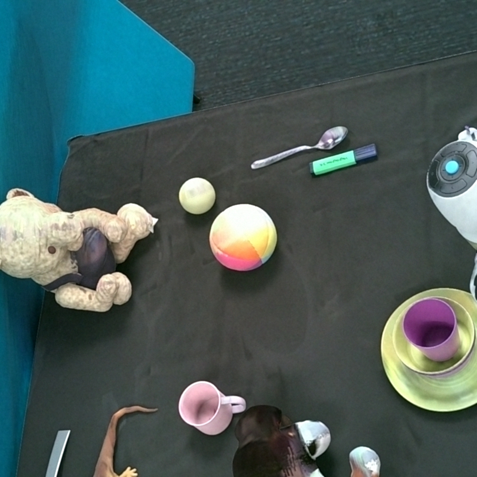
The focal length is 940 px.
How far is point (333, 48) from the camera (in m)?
2.470
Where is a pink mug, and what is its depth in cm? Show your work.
Position in the image: (207, 400)
Opposite edges: (181, 395), (231, 419)
Apparent size = sqrt((231 - 181)**2 + (419 - 395)**2) = 55 px
Real size ~ 8.6 cm
Depth = focal length * real size / apparent size = 940 * 8.6 / 55 = 147.0 cm
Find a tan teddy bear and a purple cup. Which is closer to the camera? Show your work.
Tan teddy bear: pixel (36, 235), depth ~ 151.6 cm
Purple cup: pixel (428, 316), depth ~ 137.3 cm
Compare the depths: 137.3 < 151.6
Closer: purple cup
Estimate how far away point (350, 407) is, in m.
1.414
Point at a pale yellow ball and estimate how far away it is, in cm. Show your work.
Position in the image: (195, 200)
Opposite edges: (179, 195), (215, 195)
Apparent size = 215 - 179 = 36 px
Real size ~ 6.3 cm
Depth = focal length * real size / apparent size = 940 * 6.3 / 36 = 164.5 cm
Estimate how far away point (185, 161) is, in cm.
175.2
